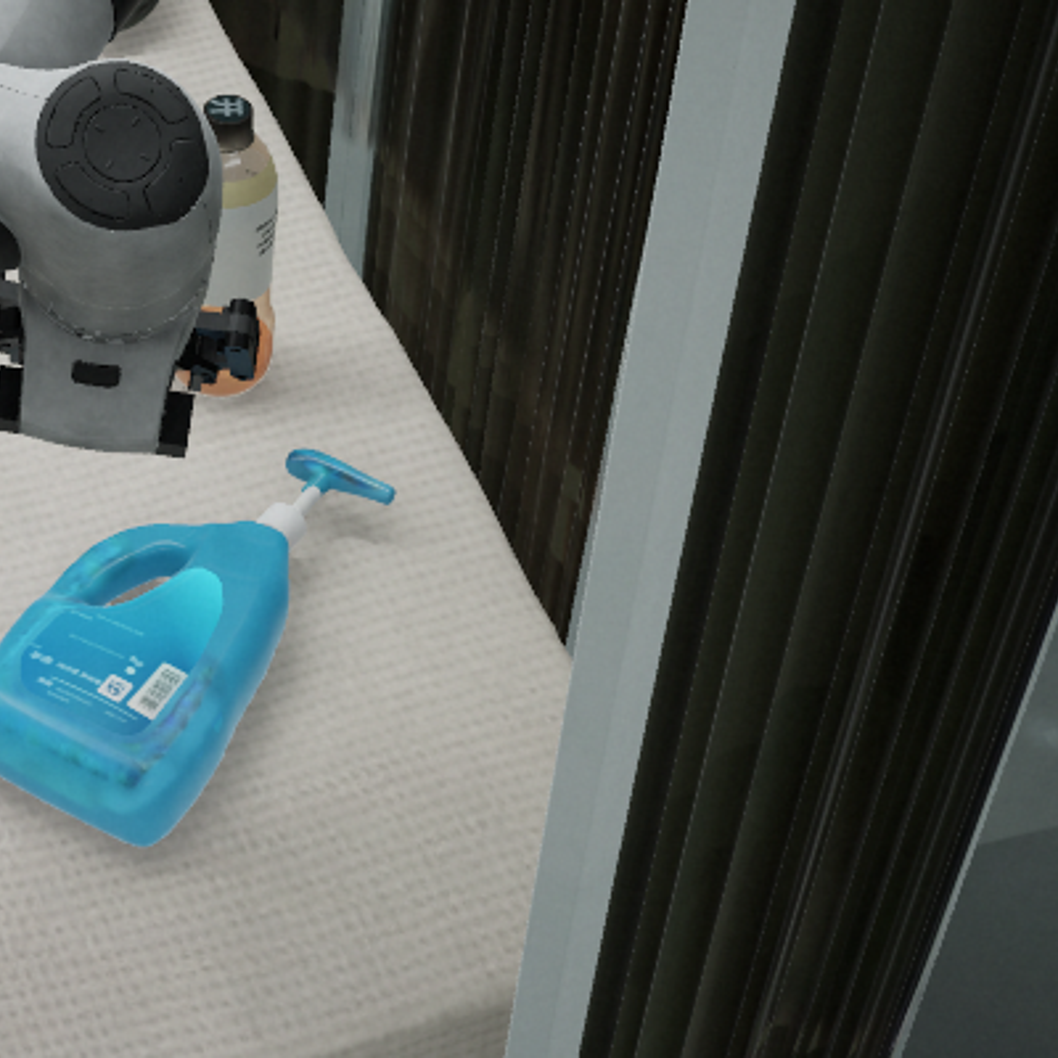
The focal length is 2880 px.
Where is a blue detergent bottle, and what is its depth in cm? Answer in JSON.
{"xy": [80, 686], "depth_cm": 155.1}
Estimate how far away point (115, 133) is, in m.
1.149
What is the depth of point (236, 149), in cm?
167.9
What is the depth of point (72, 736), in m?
1.529
